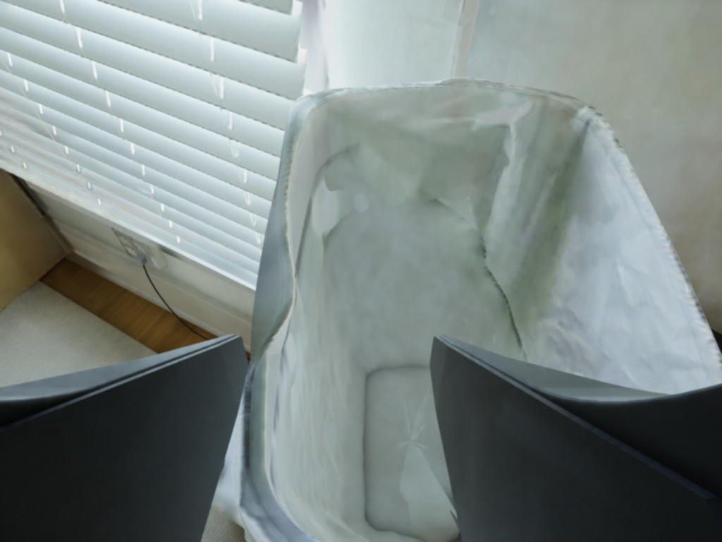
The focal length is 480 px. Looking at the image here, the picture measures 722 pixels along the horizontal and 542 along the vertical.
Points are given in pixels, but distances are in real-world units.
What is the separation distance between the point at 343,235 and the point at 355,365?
15.9 centimetres

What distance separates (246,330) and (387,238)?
94.2 centimetres

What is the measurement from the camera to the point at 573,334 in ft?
0.996

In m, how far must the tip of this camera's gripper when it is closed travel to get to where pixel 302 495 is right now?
0.176

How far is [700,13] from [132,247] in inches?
47.21

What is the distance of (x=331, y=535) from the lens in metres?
0.258

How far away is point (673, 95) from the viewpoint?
0.404 m

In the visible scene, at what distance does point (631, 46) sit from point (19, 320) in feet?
5.337

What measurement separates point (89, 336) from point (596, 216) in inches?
57.03

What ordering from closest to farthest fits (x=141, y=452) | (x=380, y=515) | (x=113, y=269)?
1. (x=141, y=452)
2. (x=380, y=515)
3. (x=113, y=269)

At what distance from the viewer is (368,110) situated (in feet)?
1.027

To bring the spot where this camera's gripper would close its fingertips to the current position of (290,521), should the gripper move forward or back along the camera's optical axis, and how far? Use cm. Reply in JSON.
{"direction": "forward", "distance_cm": 3.8}

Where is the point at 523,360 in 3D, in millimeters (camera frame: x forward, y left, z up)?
(381, -128, -70)

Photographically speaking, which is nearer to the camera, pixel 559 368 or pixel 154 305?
pixel 559 368

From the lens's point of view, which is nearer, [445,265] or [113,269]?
[445,265]

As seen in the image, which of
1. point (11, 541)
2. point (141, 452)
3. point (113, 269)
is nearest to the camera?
point (11, 541)

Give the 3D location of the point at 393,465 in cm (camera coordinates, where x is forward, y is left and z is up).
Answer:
(45.2, -3.0, -18.2)

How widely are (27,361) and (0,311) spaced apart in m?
0.216

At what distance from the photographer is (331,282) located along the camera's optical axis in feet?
1.310

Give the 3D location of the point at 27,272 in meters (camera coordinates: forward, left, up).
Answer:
(1.459, 1.009, -0.003)

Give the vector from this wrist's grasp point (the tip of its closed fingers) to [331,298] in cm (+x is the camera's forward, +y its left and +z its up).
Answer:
(28.0, 1.9, -0.4)

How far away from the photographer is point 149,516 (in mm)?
71

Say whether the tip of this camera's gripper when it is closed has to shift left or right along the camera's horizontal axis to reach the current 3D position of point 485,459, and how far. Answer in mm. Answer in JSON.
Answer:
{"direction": "right", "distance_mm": 25}

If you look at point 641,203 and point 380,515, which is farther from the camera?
point 380,515

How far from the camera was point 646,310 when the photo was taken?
9.28 inches

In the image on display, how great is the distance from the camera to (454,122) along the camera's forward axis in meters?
0.325

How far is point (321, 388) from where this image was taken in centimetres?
36.6
